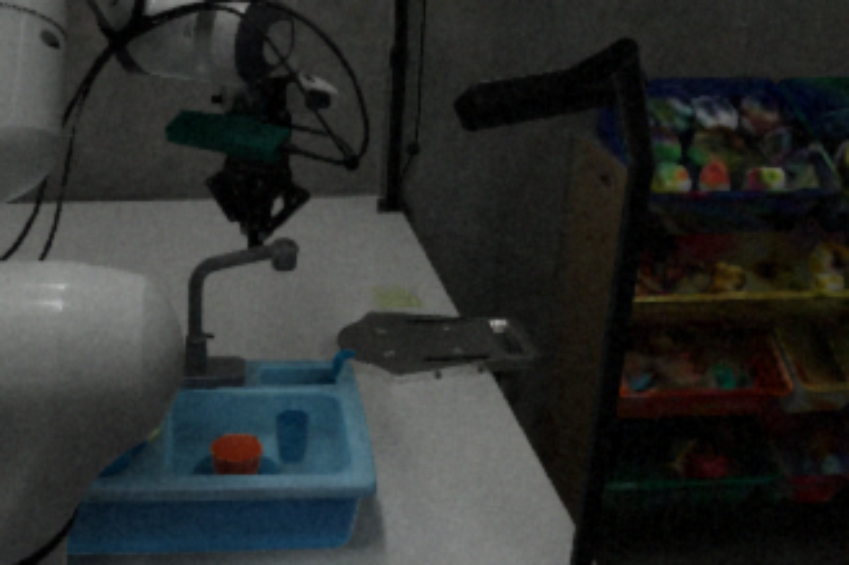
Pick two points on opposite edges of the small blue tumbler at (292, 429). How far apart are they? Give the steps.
True span ≈ 6.4 cm
Edges: (292, 407), (292, 463)
Span in pixels = 463 - 407 = 56 px
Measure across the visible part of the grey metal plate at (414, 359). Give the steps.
True span ≈ 28.1 cm
Edges: (338, 337), (536, 364)
Span in pixels = √((536 - 338)² + (364 - 337)²) = 200 px
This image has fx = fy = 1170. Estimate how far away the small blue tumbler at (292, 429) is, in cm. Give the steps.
Distance = focal length · true span / span in pixels = 1170 · 6.4 / 56 = 133.7 cm
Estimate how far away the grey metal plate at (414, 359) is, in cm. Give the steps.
Distance = focal length · true span / span in pixels = 1170 · 28.1 / 200 = 164.4 cm
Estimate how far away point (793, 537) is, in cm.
247.6
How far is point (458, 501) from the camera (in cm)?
135.6
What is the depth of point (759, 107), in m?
2.171
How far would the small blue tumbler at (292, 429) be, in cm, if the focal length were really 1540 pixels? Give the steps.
Distance = focal length · true span / span in pixels = 1540 · 6.4 / 56 = 176.0 cm
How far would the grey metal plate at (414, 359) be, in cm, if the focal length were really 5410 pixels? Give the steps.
Distance = focal length · true span / span in pixels = 5410 · 28.1 / 200 = 760.1 cm
